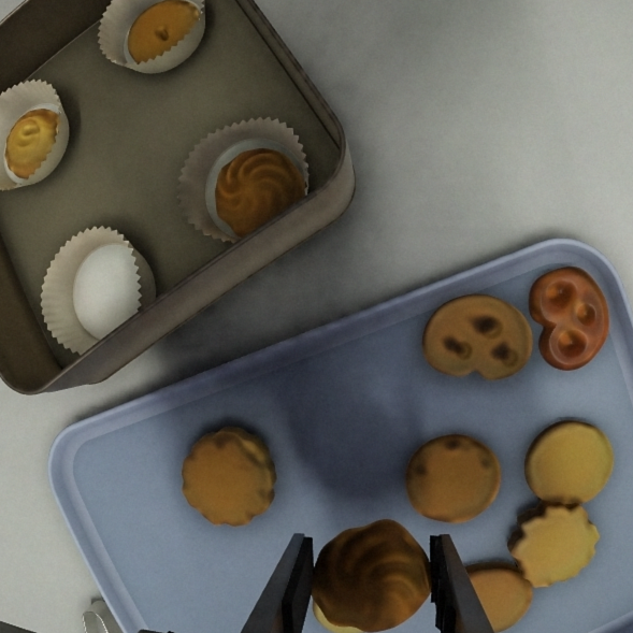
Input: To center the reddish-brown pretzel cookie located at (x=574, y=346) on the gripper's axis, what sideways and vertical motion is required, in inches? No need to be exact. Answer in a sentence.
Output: To center the reddish-brown pretzel cookie located at (x=574, y=346) on the tool axis, the gripper moves 4 in right and 3 in up.
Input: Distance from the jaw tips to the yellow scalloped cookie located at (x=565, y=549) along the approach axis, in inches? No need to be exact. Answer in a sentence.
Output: For the fingertips to be even with the yellow scalloped cookie located at (x=565, y=549), the arm must advance 2 in.
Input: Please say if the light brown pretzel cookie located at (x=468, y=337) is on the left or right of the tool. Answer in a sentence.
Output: Compared with the jaws, the light brown pretzel cookie located at (x=468, y=337) is off to the right.
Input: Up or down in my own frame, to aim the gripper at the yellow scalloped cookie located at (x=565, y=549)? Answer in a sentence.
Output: For pointing at the yellow scalloped cookie located at (x=565, y=549), the required vertical shift in the tool frame is down.
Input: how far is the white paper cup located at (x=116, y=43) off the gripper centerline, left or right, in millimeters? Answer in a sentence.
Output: Measured sideways from the fingers, the position of the white paper cup located at (x=116, y=43) is 139 mm left.
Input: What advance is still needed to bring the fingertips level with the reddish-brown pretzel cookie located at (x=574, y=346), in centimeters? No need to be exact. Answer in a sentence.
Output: Ignoring sideways offset, the reddish-brown pretzel cookie located at (x=574, y=346) is ahead of the fingertips along the approach axis by 5 cm.
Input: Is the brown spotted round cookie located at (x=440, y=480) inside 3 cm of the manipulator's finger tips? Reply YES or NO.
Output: NO
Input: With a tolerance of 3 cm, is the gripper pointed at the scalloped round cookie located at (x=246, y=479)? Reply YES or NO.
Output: NO
